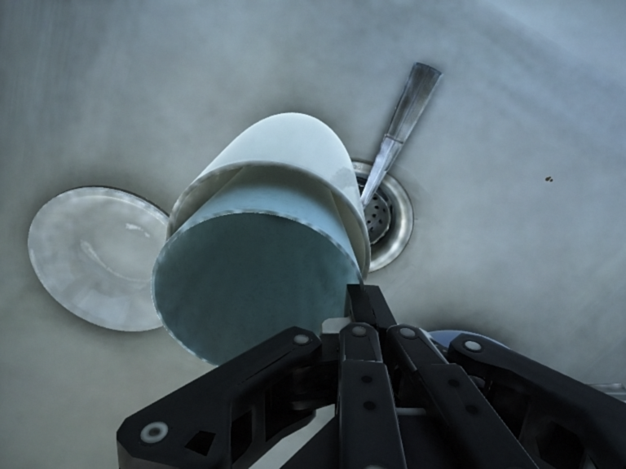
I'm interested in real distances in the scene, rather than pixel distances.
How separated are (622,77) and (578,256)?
0.162m

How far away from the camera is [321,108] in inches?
11.78

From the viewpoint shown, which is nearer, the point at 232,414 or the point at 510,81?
the point at 232,414

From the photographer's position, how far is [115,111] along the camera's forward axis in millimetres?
307

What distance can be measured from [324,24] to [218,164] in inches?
6.17

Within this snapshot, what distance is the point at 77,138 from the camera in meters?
0.313

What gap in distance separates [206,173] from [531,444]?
0.145 m

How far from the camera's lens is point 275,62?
0.286 m

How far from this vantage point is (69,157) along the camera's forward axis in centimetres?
32.0

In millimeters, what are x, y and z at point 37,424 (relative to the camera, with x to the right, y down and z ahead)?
(-202, 140, 291)

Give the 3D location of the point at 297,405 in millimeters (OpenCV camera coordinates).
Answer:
(-5, 50, 115)

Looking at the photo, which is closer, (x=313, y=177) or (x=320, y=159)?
(x=313, y=177)

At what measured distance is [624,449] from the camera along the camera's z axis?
0.083 metres

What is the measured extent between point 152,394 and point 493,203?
0.331 m

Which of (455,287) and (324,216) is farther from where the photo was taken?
(455,287)

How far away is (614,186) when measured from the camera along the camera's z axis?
304 millimetres

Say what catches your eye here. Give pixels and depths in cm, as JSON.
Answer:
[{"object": "metal fork", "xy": [416, 87], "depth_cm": 28.0}, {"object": "white dish", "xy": [103, 249], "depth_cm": 35.9}]

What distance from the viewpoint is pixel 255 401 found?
9.9cm
